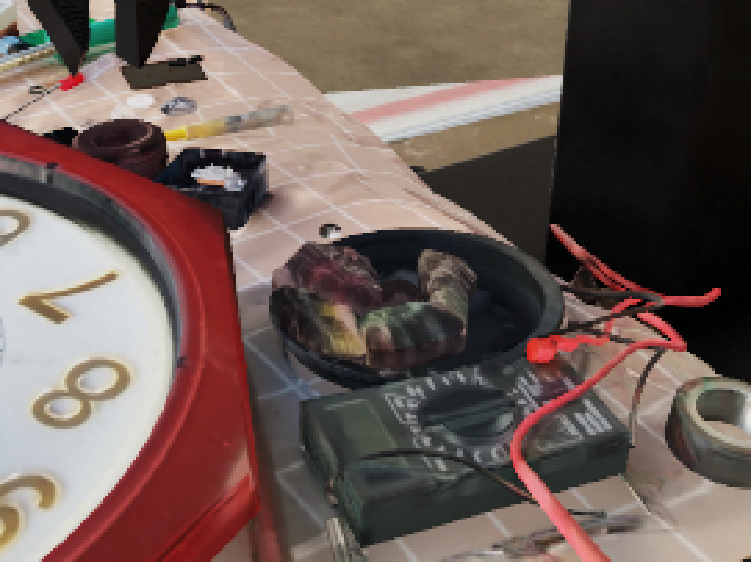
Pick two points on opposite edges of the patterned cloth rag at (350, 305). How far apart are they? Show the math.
Physical span ≈ 9.7 cm
Opposite edges: (274, 300), (467, 313)
Apparent span = √((467 − 274)² + (313 − 300)²) = 193 px
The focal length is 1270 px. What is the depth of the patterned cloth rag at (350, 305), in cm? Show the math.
Depth = focal length × physical span / apparent span = 1270 × 9.7 / 193 = 63.8 cm
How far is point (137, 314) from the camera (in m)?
0.567
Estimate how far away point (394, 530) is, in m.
0.511
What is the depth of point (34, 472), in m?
0.484
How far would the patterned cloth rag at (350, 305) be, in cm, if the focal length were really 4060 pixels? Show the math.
Depth = focal length × physical span / apparent span = 4060 × 9.7 / 193 = 204.1 cm
